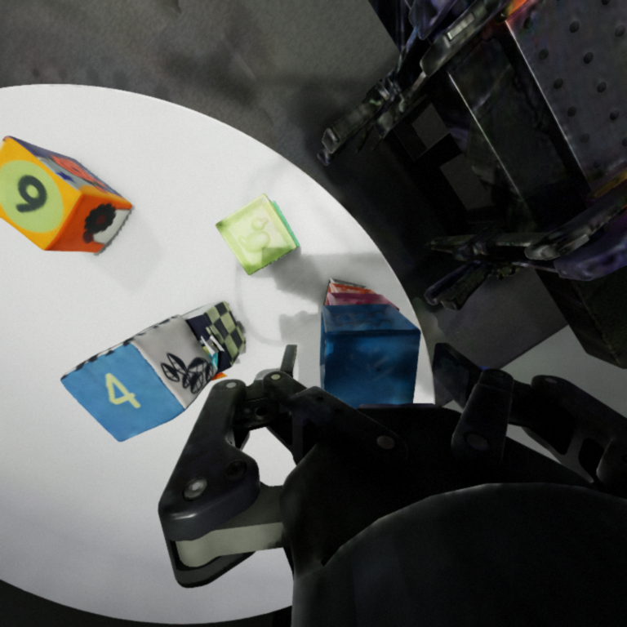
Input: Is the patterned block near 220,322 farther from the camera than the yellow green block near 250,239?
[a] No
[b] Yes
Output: [b] Yes
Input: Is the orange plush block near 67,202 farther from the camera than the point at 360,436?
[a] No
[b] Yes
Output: [b] Yes
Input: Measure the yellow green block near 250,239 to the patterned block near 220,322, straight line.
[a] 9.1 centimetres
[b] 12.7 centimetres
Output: [b] 12.7 centimetres
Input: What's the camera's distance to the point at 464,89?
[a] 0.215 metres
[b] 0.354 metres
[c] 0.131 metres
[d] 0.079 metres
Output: [a] 0.215 metres
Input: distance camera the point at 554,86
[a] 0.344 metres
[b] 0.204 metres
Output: [b] 0.204 metres
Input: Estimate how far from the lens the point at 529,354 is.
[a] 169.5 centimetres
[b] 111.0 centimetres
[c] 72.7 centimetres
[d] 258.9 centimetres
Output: [b] 111.0 centimetres
